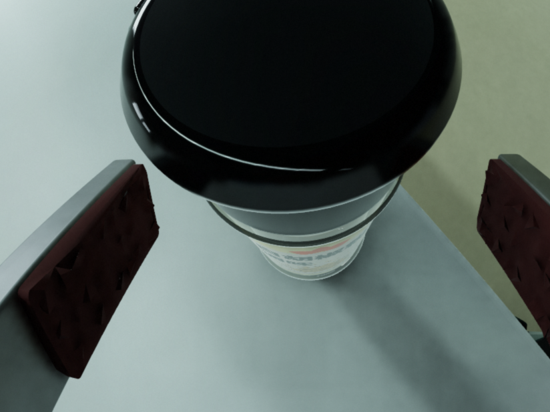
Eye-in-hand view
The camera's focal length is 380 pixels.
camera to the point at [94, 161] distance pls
about 16.0cm
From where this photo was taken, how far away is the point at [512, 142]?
about 90.6cm
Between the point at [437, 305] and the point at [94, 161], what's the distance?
about 15.5cm
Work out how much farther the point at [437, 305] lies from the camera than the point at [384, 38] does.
about 9.3cm
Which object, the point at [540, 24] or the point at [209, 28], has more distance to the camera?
the point at [540, 24]
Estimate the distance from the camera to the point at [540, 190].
about 5.1cm
